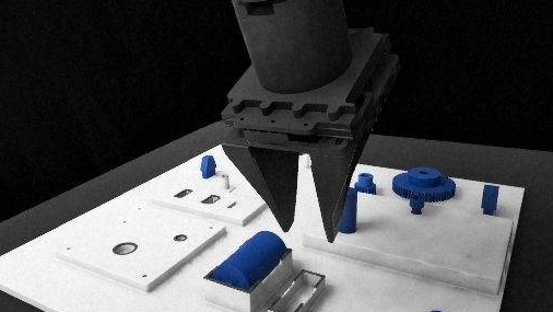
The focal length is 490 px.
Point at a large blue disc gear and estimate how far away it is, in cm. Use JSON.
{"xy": [431, 182], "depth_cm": 49.7}
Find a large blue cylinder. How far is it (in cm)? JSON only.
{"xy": [269, 251], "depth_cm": 36.3}
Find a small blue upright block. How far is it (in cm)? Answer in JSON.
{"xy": [210, 163], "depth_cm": 58.5}
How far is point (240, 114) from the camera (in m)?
0.281
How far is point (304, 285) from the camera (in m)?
0.368
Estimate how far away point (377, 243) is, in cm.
39.4
